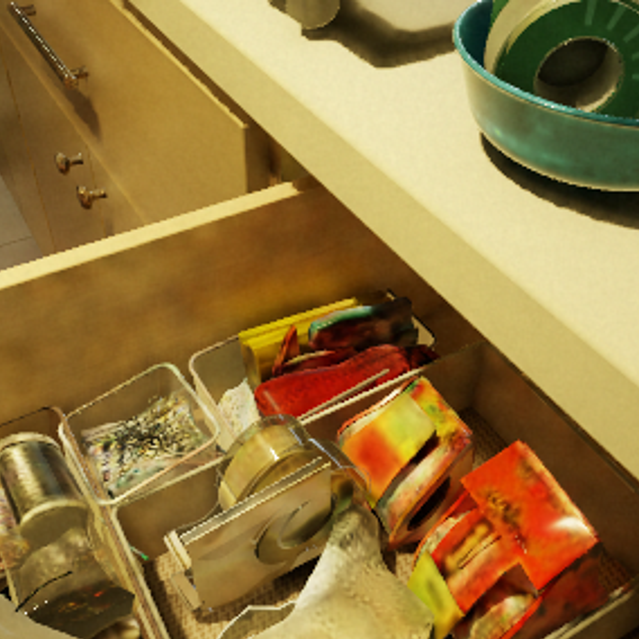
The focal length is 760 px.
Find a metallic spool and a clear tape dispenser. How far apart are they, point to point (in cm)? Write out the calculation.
Metallic spool: pixel (28, 473), depth ≈ 36.8 cm
Clear tape dispenser: pixel (329, 480), depth ≈ 34.8 cm
Gap across the image ≈ 14.5 cm
Depth gap = 36.8 - 34.8 = 2.0 cm
Total distance = √(gap across the image² + depth gap²) = √(14.5² + 2.0²) = 14.6 cm
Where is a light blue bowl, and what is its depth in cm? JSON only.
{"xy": [599, 165], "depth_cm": 25.4}
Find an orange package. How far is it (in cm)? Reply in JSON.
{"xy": [520, 547], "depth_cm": 30.1}
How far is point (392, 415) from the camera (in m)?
0.379
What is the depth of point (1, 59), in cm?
110.2
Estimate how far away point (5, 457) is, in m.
0.379
